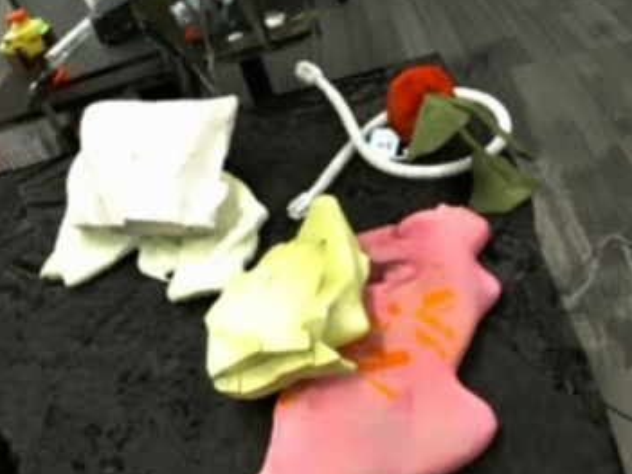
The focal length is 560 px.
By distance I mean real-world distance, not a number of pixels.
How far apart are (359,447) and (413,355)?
0.240 ft

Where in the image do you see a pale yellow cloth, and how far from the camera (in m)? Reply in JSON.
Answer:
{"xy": [287, 316], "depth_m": 0.374}

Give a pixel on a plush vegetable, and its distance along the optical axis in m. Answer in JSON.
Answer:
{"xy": [411, 110], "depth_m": 0.534}

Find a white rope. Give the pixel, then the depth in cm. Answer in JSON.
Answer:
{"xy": [306, 199], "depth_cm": 55.4}

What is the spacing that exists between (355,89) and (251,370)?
42.2 cm

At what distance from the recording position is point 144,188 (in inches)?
20.38

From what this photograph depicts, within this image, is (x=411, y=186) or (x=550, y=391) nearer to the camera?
(x=550, y=391)

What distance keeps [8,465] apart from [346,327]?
32.6 centimetres

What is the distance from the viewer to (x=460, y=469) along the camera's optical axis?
1.160 ft

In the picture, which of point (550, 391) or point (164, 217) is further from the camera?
point (164, 217)

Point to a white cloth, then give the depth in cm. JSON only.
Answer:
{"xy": [148, 188], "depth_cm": 51.6}

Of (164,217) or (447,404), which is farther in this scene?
(164,217)

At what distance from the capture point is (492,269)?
457 millimetres

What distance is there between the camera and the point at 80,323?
525 mm

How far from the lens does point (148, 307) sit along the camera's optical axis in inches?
20.53

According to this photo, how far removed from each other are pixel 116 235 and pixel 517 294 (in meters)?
0.402

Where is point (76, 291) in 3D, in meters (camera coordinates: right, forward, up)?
(-0.252, 0.558, -0.063)

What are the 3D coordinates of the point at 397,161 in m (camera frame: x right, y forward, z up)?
(0.085, 0.574, 0.077)

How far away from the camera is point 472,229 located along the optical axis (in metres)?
0.451

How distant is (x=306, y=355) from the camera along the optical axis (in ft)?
1.184

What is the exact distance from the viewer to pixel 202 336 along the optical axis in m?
0.483
